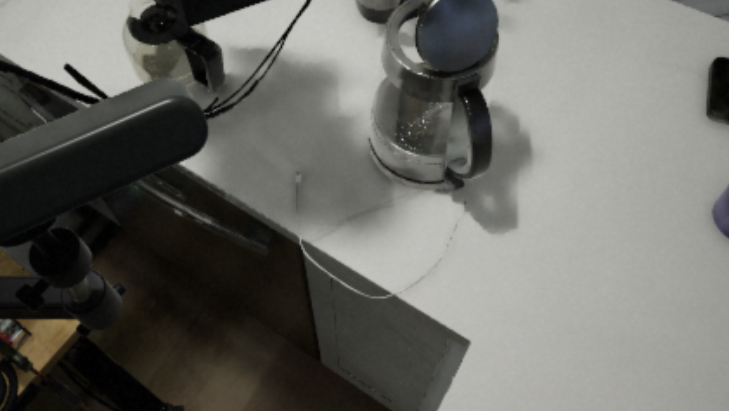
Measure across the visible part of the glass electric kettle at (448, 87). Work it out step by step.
Actual span: about 13.5 cm
Edge pixels: (376, 83), (491, 90)
Span in pixels = sqrt((491 - 376)^2 + (90 - 83)^2) = 115 px
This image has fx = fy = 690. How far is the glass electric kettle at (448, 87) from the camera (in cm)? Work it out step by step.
Distance from the camera = focal length * actual span / span in pixels = 690 * 13.5 / 115 = 81.0 cm
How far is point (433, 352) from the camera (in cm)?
101.1
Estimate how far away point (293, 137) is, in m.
0.99
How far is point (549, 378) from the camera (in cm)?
79.6
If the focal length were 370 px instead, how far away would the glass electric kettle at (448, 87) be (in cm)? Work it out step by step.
Distance from the camera = focal length * actual span / span in pixels = 370 * 13.5 / 115 = 43.4 cm
